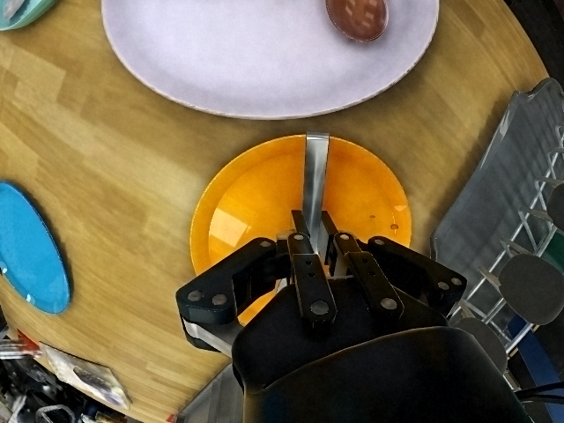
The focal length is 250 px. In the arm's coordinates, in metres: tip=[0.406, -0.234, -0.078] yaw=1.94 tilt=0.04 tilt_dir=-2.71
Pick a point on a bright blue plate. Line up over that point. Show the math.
Bright blue plate: pixel (41, 265)
Going straight down, the gripper lands at: (306, 219)
Offset right in the picture ≈ -0.295 m
Offset up in the picture ≈ -0.065 m
Picture right, in the arm's axes = (cos(yaw), sin(yaw)) = (cos(1.94), sin(1.94)) = (-0.361, 0.933)
Picture up, in the arm's axes = (-sin(yaw), cos(yaw)) = (-0.933, -0.361)
Move = offset right · picture right + offset up · picture up = -0.295 · (-0.361, 0.933) + (-0.065) · (-0.933, -0.361) = (0.167, -0.252) m
Target = tip + move = (0.406, -0.234) + (0.167, -0.252) = (0.573, -0.486) m
Distance to move = √(0.167² + (-0.252)²) = 0.302 m
Lined up to begin with (within 0.02 m)? 0.302 ≥ 0.02, so no
